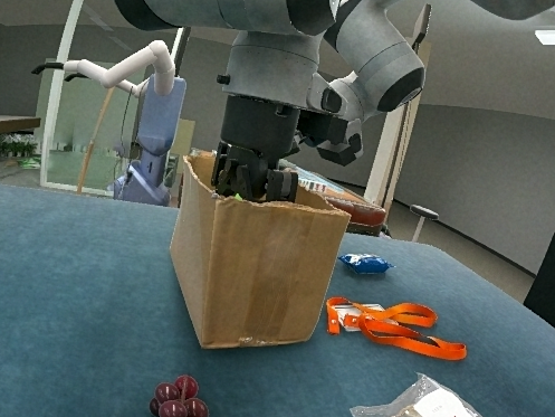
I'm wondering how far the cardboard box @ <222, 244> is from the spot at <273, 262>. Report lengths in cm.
4.9 cm
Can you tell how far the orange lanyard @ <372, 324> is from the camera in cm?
35.5 cm
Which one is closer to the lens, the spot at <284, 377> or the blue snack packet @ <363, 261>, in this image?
the spot at <284, 377>
